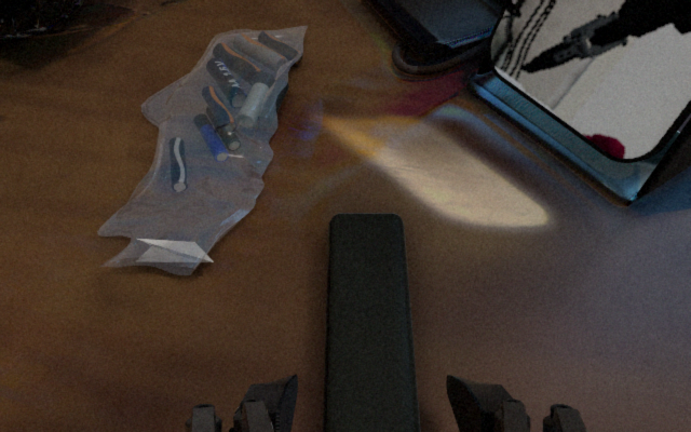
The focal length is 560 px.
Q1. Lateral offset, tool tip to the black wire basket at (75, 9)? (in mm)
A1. left: 253 millimeters

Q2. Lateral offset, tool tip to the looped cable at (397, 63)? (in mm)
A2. right: 29 millimeters

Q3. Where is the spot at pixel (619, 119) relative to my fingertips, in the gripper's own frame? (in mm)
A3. right: 153 millimeters, then up: 124 millimeters, then forward: 111 millimeters

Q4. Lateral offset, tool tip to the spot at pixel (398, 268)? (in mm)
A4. right: 18 millimeters

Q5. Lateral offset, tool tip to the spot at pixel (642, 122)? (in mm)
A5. right: 161 millimeters

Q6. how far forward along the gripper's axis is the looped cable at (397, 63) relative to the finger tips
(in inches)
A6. 8.5 inches

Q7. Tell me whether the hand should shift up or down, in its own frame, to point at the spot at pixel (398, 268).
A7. up

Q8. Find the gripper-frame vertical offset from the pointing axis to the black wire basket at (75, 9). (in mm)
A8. up: 248 millimeters

